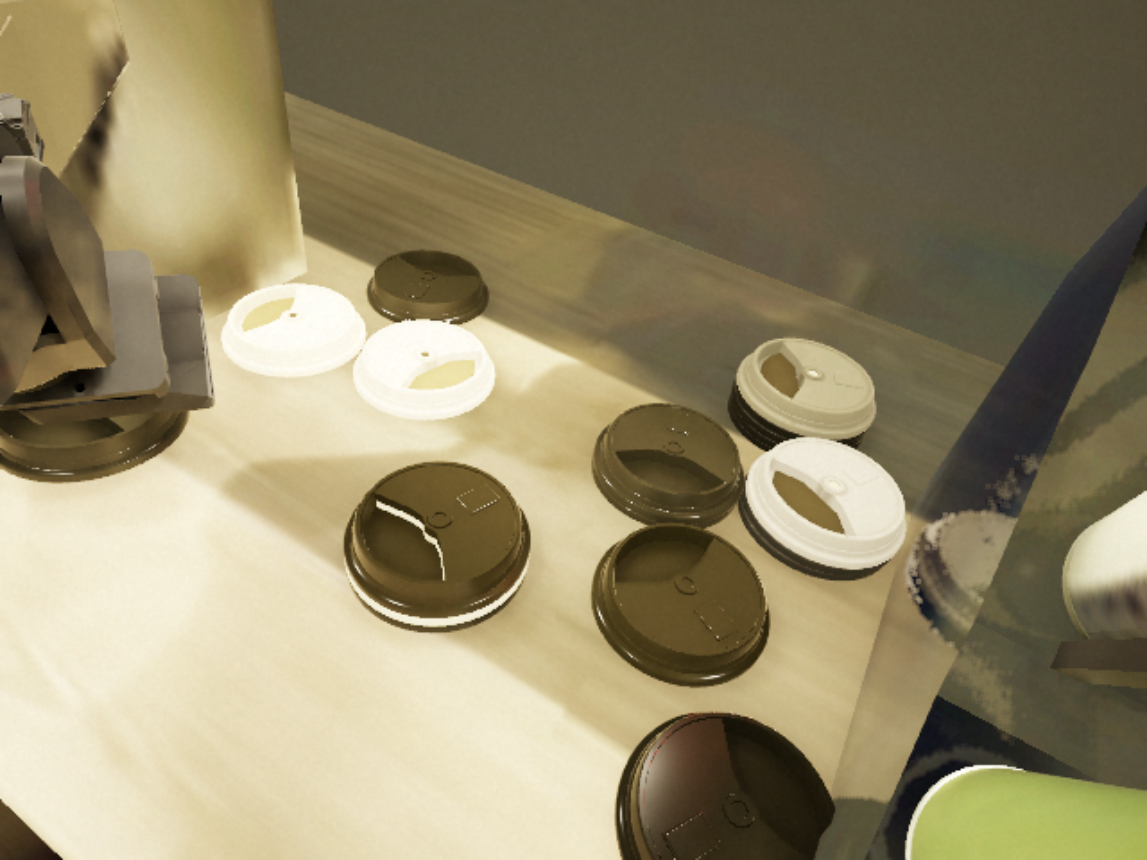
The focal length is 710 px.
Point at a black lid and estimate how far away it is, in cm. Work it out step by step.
Position in the image: (674, 595)
Edge pixels: (598, 563), (764, 646)
Span in pixels = √((764 − 598)² + (646 − 563)²) = 186 px
Real span ≈ 9.2 cm
Distance = focal length × real span / span in pixels = 710 × 9.2 / 186 = 35.1 cm
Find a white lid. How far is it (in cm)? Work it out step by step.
Position in the image: (438, 378)
Edge pixels: (353, 369), (494, 369)
Span in pixels = 494 − 353 = 141 px
Real span ≈ 9.2 cm
Distance = focal length × real span / span in pixels = 710 × 9.2 / 141 = 46.3 cm
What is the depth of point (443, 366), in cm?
47.4
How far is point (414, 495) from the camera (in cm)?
36.3
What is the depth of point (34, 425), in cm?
36.7
